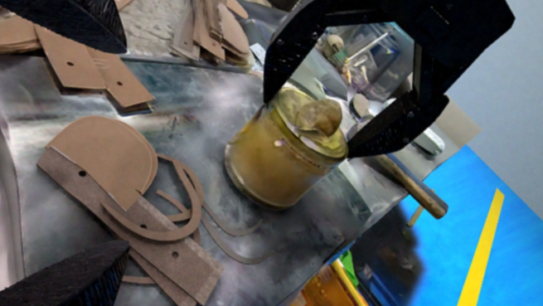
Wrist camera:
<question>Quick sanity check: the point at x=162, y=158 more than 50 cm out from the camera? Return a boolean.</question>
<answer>false</answer>
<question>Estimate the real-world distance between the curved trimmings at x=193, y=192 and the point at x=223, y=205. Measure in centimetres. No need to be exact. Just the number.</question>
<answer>3</answer>
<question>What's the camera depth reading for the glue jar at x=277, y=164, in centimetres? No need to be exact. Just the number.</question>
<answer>29</answer>
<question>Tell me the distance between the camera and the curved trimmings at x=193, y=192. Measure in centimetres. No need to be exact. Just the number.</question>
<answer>27</answer>
